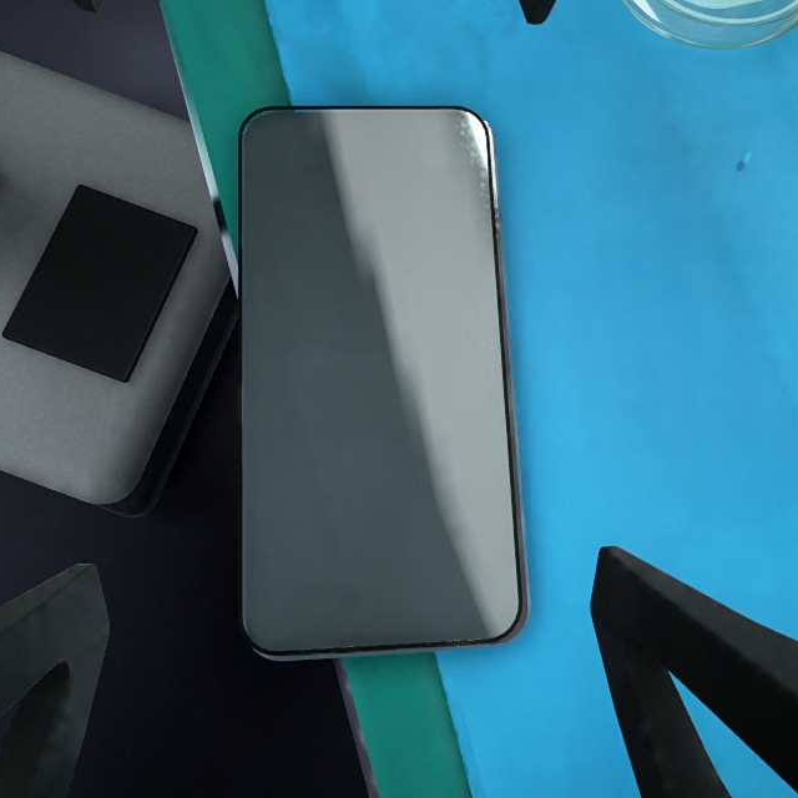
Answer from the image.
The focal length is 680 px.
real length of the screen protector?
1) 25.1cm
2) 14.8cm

2

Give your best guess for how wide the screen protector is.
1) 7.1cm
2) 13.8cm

1

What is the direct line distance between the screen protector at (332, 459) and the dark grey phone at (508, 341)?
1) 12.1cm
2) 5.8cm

2

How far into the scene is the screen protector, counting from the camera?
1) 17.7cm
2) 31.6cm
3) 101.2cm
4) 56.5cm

1

